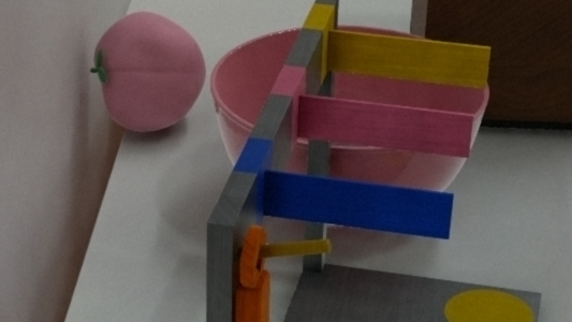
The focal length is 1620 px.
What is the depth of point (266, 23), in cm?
111.0
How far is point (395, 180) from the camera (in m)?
0.826
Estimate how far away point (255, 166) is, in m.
0.622
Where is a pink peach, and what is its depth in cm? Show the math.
Pixel: (156, 60)
Edges: (126, 15), (172, 124)
Apparent span = √((172 - 126)² + (124 - 15)²) = 118 px
True span ≈ 6.9 cm
Distance = focal length · true span / apparent span = 1620 · 6.9 / 118 = 94.7 cm
